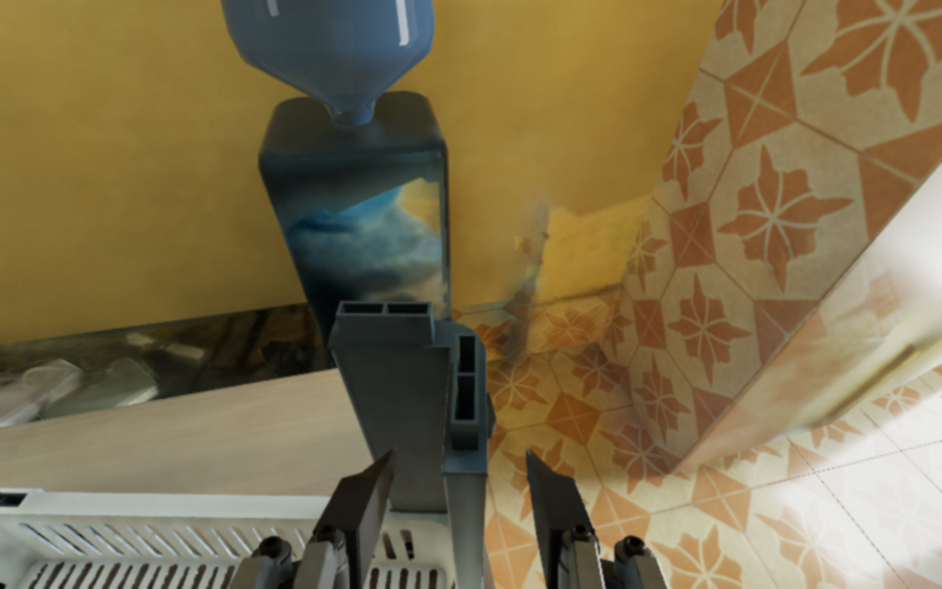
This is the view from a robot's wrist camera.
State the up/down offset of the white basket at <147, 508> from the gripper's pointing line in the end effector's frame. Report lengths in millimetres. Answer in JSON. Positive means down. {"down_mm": 115}
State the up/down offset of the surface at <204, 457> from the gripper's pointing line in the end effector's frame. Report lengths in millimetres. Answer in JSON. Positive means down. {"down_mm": 139}
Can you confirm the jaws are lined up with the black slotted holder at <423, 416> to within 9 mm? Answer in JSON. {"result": false}
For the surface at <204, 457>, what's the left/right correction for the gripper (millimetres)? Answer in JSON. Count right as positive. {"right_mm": -277}
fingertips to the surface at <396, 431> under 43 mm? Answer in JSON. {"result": false}
